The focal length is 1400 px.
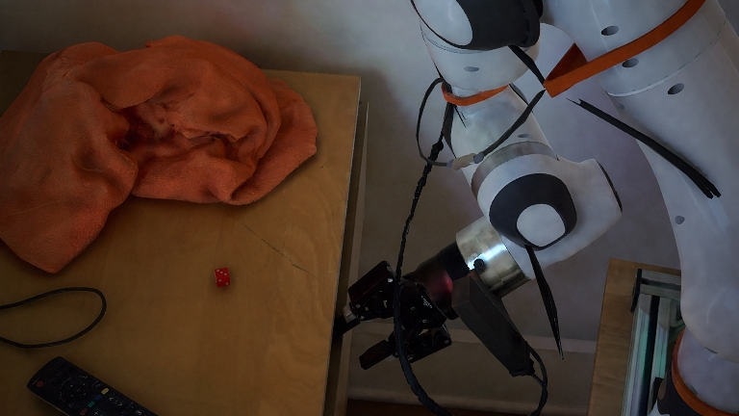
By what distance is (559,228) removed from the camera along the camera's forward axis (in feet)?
4.835

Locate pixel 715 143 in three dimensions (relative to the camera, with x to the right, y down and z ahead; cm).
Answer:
(26.6, -5.0, 108.1)

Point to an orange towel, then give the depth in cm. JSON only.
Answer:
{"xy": [130, 138], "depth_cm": 170.6}

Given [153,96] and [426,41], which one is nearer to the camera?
[426,41]

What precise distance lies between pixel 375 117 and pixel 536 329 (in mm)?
523

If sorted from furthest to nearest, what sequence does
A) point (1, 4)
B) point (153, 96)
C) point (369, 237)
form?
point (369, 237), point (1, 4), point (153, 96)

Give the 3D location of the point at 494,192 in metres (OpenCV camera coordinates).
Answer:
(0.128, -0.016, 1.445)

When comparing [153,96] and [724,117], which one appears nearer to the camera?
[724,117]

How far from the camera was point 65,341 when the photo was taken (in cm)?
149.4

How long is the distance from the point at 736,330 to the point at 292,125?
0.799 metres

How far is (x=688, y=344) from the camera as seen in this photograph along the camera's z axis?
4.150ft

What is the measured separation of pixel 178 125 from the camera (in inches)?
65.05

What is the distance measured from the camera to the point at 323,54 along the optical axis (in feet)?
6.227

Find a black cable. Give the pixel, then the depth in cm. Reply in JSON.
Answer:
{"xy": [9, 342], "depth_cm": 151.5}

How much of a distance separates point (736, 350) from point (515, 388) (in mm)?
1291

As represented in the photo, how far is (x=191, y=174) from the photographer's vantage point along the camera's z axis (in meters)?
1.642

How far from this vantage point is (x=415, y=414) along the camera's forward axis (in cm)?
239.6

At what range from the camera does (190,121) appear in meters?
1.649

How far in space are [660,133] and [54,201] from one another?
2.576 ft
